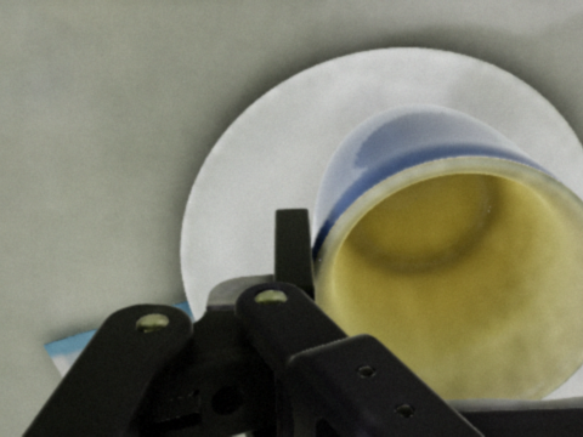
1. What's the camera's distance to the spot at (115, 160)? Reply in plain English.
It's roughly 255 mm from the lens.
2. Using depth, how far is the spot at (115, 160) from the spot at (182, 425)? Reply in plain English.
~150 mm
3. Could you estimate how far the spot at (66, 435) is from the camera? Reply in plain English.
94 mm, roughly.
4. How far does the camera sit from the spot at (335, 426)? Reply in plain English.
Close to 93 mm.
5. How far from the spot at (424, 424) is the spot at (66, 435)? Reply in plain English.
43 mm or so.
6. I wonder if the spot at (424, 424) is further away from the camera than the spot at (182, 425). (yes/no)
no
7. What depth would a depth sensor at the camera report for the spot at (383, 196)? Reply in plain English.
Somewhere near 146 mm.
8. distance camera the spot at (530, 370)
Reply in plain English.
That's 167 mm.
